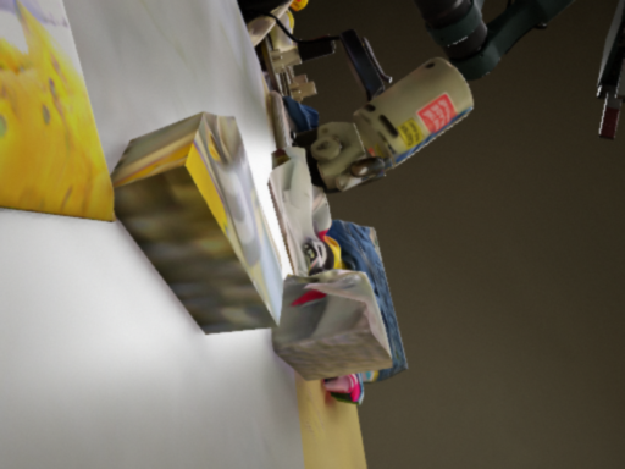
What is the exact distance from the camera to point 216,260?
294 millimetres

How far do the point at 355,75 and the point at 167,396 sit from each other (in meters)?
0.622

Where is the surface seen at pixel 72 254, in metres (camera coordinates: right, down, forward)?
(-0.077, 0.006, 0.229)

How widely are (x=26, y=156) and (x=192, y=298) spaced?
0.135 metres

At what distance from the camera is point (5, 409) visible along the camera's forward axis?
0.172 m

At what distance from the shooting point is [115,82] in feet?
1.020

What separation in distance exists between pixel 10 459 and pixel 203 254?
13.2cm

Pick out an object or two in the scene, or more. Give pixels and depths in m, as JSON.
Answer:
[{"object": "electric cloth cutter", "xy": [397, 138], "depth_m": 0.755}]

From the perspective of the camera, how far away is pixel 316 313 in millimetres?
505

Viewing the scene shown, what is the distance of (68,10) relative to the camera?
10.93 inches

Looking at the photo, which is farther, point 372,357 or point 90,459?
point 372,357

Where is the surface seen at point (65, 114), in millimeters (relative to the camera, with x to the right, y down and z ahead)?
(-76, -37, 222)

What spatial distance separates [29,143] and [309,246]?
53.0cm

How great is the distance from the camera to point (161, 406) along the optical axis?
27.2cm

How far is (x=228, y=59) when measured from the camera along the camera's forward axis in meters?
0.625

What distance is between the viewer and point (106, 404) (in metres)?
0.226

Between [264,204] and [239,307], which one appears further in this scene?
[264,204]

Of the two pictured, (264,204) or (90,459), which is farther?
(264,204)
